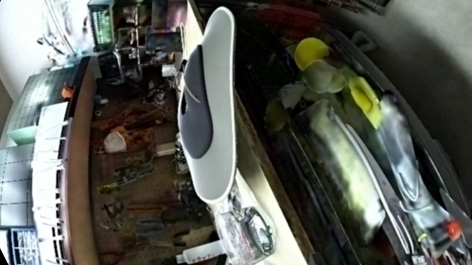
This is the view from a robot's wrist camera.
**Tell the distance of the fingers tips to the white hat at (216, 130).**
187 millimeters.

**I need to point straight at point (212, 114). How much left/right, how much up/down?**
Left by 70 millimeters; up by 104 millimeters.

**Distance of the clear plastic container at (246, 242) from the gripper fingertips?**
162 millimeters.

